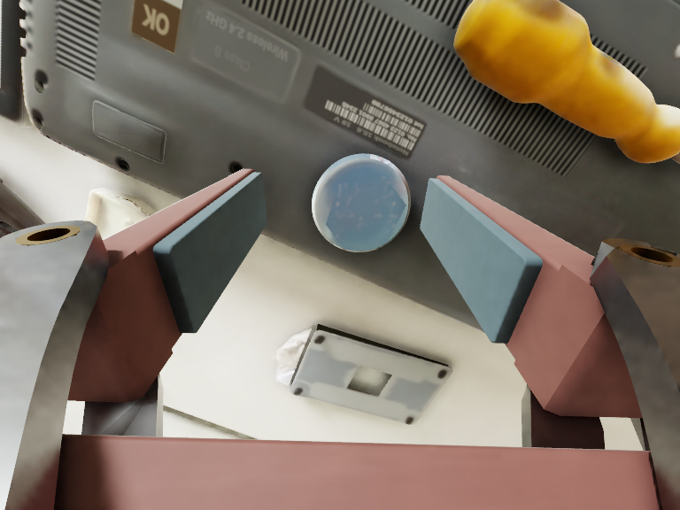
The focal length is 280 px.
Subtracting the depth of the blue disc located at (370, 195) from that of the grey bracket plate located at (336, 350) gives 72 millimeters.
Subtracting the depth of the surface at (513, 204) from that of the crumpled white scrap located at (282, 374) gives 80 millimeters.
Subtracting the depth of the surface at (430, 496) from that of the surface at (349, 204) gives 103 millimeters.
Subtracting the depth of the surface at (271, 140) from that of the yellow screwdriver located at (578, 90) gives -30 millimeters.
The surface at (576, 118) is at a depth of 96 millimeters.
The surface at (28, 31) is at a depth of 112 millimeters.
